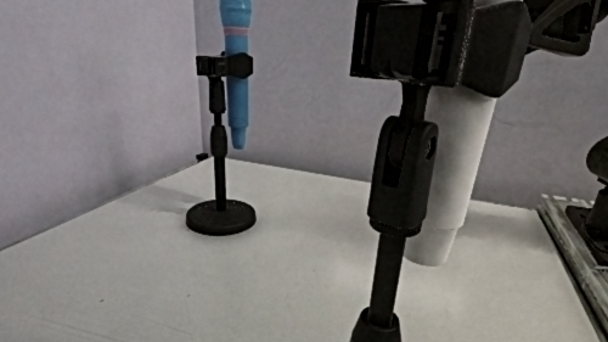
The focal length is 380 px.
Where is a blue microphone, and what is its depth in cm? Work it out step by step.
Location: (236, 1)
Edge pixels: (220, 15), (251, 15)
Span in pixels = 251 - 220 = 31 px
Actual span ~ 4.2 cm
Depth = focal length * actual span / span in pixels = 380 * 4.2 / 31 = 51.5 cm
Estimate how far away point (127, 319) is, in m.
0.387
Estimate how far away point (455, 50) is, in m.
0.110
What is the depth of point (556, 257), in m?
0.545
